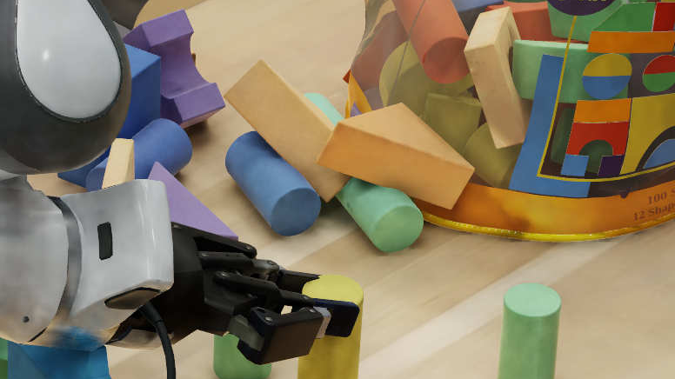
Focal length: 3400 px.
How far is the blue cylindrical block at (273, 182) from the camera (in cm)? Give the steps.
Real size ≈ 3.8 cm
Edges: (250, 201), (293, 166)
Apparent size = √((293 − 250)² + (201 − 166)²) = 55 px
Distance = focal length × real size ÷ apparent size = 3400 × 3.8 ÷ 55 = 234.9 cm
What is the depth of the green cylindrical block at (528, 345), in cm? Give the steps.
Real size ≈ 3.7 cm
Edges: (499, 343), (557, 348)
Apparent size = √((557 − 499)² + (348 − 343)²) = 58 px
Distance = focal length × real size ÷ apparent size = 3400 × 3.7 ÷ 58 = 216.9 cm
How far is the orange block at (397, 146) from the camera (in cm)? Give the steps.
Real size ≈ 10.2 cm
Edges: (335, 125), (473, 172)
Apparent size = √((473 − 335)² + (172 − 125)²) = 146 px
Distance = focal length × real size ÷ apparent size = 3400 × 10.2 ÷ 146 = 237.5 cm
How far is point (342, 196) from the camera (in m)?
2.33
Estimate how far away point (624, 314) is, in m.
2.26
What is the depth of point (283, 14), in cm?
255.4
